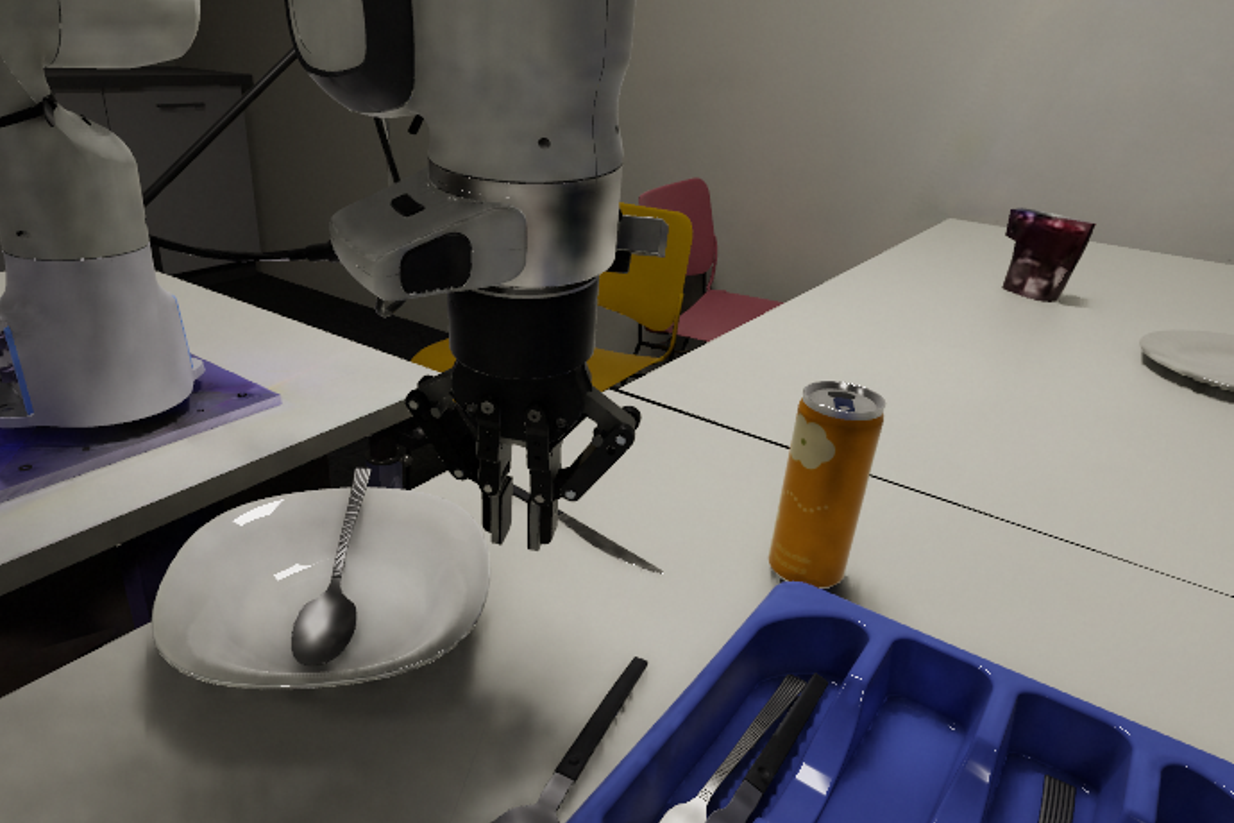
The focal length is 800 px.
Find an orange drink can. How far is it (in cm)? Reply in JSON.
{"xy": [830, 451], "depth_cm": 54.8}
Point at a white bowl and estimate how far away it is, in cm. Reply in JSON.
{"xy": [288, 544], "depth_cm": 59.6}
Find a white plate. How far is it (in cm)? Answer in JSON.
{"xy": [1195, 358], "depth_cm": 109.0}
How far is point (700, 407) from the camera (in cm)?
89.0
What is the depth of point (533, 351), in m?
0.375
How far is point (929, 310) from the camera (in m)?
1.264
